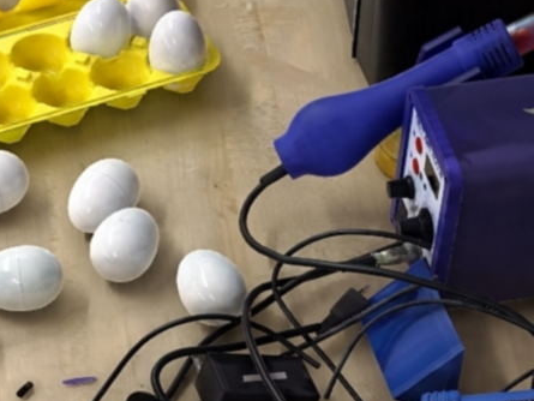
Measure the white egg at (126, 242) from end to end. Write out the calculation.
Actual size ≈ 5.6 cm
Edge pixels: (98, 271), (152, 217)
Size in the image = √((152 - 98)² + (271 - 217)²) = 76 px
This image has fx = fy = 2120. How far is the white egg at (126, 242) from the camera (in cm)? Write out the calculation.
Distance from the camera = focal length · actual size / size in the image = 2120 · 5.6 / 76 = 156.2 cm
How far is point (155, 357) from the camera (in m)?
1.460
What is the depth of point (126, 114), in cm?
162.4
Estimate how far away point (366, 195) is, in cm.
156.8
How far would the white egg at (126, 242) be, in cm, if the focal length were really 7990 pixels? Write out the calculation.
Distance from the camera = focal length · actual size / size in the image = 7990 · 5.6 / 76 = 588.7 cm
